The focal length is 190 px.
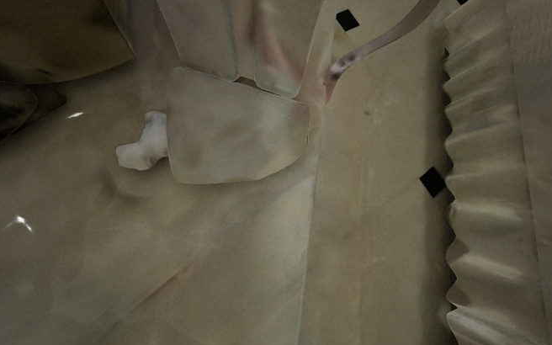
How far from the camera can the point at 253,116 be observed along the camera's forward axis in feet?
0.608

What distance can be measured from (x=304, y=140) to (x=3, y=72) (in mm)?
274

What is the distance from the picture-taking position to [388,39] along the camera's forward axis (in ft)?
0.686

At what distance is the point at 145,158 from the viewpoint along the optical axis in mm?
203

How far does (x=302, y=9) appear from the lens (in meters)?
0.141

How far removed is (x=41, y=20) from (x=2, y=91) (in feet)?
0.247

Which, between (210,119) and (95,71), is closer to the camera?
(210,119)

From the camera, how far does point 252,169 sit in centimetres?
18.6

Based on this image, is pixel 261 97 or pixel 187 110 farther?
pixel 261 97

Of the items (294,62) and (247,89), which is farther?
(247,89)

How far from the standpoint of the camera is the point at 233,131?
184 millimetres

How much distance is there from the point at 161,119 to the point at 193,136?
54 millimetres

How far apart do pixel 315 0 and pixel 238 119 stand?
4.37 inches

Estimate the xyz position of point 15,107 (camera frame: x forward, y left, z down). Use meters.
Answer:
(0.189, 0.223, -0.061)

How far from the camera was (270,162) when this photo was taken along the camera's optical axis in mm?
193

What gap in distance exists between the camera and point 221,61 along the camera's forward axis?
0.668 ft

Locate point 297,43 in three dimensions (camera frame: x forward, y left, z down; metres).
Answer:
(0.166, -0.021, -0.120)
